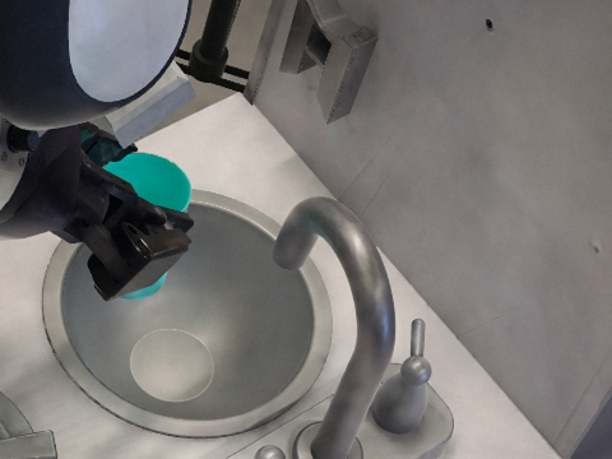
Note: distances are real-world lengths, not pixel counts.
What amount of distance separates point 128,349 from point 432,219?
7.80 inches

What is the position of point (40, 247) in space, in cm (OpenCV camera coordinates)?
(-15.0, 1.0, 111.8)

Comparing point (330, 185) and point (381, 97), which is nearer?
point (381, 97)

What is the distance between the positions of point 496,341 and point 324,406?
0.107m

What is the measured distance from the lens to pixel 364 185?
1.150m

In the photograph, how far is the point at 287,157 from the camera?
46.90 inches

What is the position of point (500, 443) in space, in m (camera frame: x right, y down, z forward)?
(0.108, 0.119, 1.107)

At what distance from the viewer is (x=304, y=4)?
108.4 centimetres

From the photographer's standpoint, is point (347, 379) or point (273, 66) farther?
point (273, 66)

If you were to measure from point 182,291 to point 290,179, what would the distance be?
0.303 ft

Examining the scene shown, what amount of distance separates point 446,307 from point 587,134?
0.648 feet

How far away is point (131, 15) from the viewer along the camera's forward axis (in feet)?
2.271

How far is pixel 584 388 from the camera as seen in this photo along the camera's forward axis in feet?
3.489

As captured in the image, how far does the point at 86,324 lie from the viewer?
3.748 feet

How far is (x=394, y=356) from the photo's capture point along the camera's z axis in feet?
3.692

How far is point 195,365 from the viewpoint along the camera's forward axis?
3.825 ft

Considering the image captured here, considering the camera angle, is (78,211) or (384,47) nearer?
(78,211)
